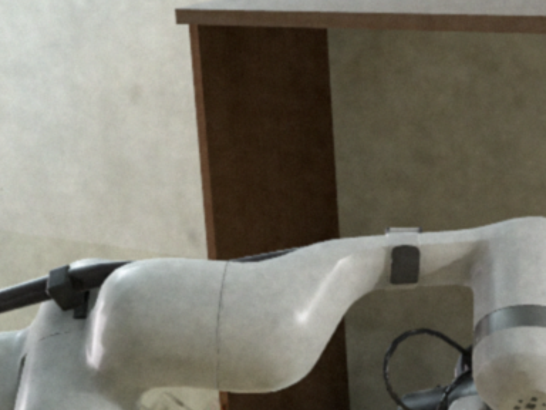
point [273, 242] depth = 1.82 m.
point [310, 359]–point [51, 403] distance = 0.22 m.
dist point [26, 32] to point [127, 14] = 0.19 m.
point [51, 403] distance from lens = 1.34 m.
estimated depth of point [182, 346] = 1.31 m.
point [310, 359] depth (from camera) = 1.34 m.
point [252, 237] distance from lens = 1.78 m.
distance camera to point [26, 32] = 2.18 m.
